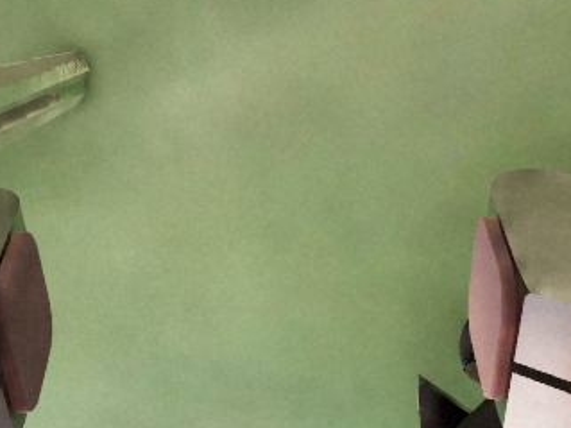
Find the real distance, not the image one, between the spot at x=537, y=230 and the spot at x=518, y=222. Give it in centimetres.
Approximately 0.4 centimetres.
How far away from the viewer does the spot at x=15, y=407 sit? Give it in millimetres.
Approximately 146 millimetres.
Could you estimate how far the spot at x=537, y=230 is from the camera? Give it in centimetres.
Approximately 14.8 centimetres.
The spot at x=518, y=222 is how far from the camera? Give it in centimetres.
Approximately 15.0 centimetres.
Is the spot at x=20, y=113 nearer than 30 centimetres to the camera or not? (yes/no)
No.
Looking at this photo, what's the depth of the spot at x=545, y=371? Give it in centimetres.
Approximately 13.6 centimetres.
